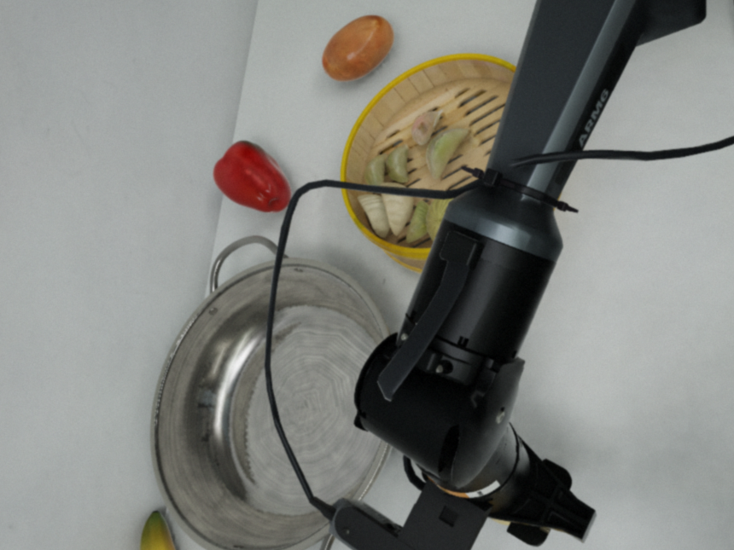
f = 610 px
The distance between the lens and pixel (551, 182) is 10.4 inches.
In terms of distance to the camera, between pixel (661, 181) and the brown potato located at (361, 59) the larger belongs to the brown potato located at (361, 59).
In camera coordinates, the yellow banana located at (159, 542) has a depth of 25.2 inches.
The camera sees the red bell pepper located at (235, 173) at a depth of 27.6 inches.
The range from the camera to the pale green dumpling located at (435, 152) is 23.7 inches.
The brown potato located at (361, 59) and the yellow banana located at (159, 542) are 22.2 inches apart.
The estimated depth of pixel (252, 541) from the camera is 22.6 inches.
